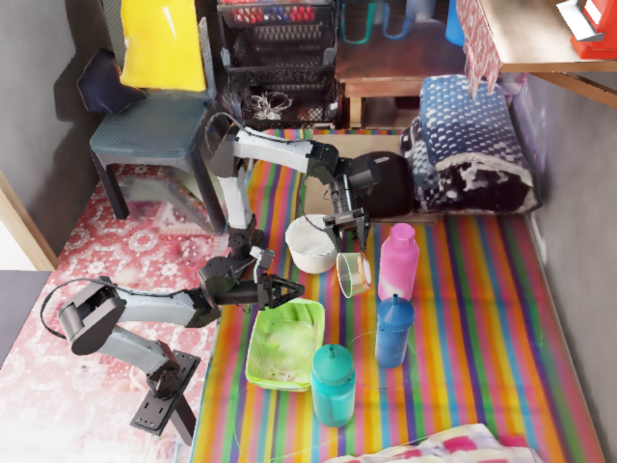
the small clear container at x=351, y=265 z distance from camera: 1.14 m
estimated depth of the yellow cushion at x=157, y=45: 1.85 m
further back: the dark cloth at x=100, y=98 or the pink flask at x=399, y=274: the dark cloth
